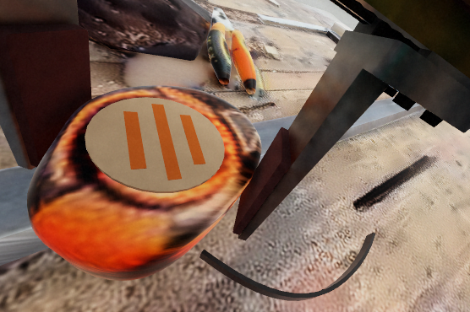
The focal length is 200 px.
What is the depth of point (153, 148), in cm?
6.5
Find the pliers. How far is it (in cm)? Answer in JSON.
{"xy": [214, 50], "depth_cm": 23.8}
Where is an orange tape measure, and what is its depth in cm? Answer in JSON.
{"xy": [179, 164], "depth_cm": 6.6}
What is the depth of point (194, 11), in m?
0.269
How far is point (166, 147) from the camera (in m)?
0.067
